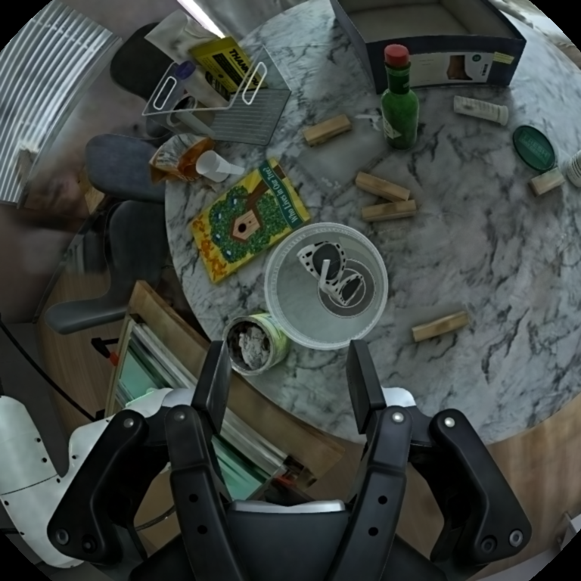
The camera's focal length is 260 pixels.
Q1. Compare the depth of the green bottle at (397, 110) and the yellow book at (266, 215). Which is farther?
A1. yellow book

Q2. What's the camera's distance to the clear box at (245, 117) in millimetres?
A2. 320

Q3. Which is farther out, the white paper pouch at (181, 33) or pixel (345, 45)?
A3. pixel (345, 45)

Q4. For this image, determine the depth of the block at (386, 188). [millimetres]
A4. 308

Q5. Pixel (240, 445) or pixel (440, 529): which one is nearer the camera?
A5. pixel (240, 445)

Q6. Find the depth of pixel (216, 442). [millimetres]
A6. 429

